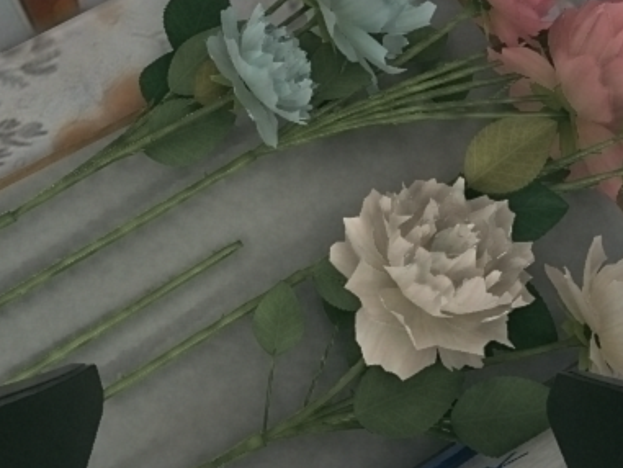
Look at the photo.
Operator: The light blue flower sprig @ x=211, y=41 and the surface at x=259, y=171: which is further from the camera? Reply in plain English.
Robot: The surface at x=259, y=171, it's more distant.
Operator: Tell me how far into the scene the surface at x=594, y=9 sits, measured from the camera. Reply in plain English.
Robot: The surface at x=594, y=9 sits about 30.4 centimetres away.
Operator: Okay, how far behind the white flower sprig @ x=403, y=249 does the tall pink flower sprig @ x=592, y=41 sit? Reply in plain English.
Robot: Around 5.3 centimetres deeper.
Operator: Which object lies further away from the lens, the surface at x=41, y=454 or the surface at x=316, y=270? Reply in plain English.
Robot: The surface at x=316, y=270 is further.
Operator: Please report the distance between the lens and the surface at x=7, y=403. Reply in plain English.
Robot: Around 9.0 centimetres.
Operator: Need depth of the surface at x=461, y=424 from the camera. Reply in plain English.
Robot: The surface at x=461, y=424 sits about 27.1 centimetres away.
